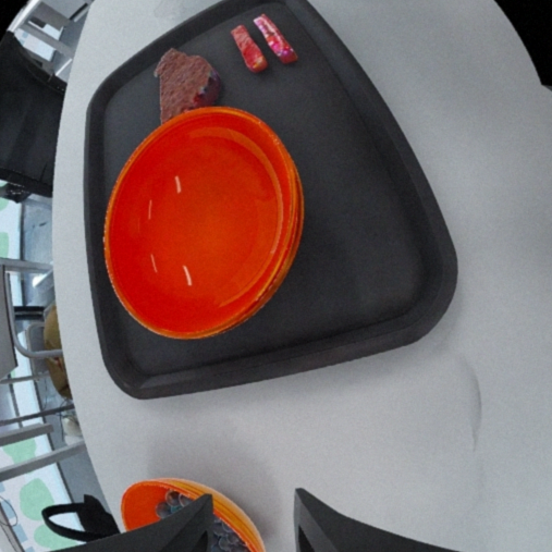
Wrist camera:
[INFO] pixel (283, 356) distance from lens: 20 cm.
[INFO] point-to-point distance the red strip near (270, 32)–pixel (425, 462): 40 cm.
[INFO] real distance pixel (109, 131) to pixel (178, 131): 21 cm.
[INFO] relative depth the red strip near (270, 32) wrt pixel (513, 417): 8 cm.
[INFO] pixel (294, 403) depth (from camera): 21 cm.
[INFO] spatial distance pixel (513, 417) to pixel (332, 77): 31 cm.
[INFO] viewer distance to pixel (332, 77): 22 cm.
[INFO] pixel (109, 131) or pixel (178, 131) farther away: Pixel (109, 131).
